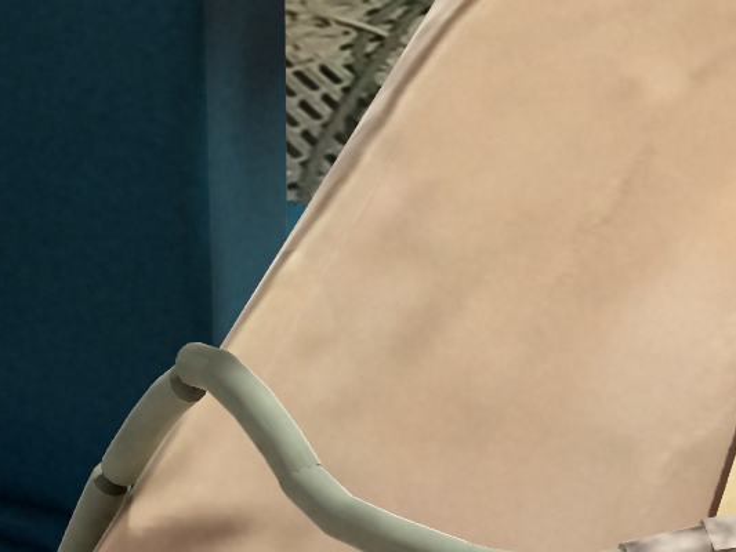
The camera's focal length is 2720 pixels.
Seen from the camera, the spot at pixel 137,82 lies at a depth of 1.26 metres.
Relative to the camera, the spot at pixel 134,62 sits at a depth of 1.26 metres.
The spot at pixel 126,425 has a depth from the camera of 0.65 metres.
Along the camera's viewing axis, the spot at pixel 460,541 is 0.59 metres out.
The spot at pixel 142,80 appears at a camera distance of 1.26 metres.
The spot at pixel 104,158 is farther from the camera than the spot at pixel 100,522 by 0.61 metres.
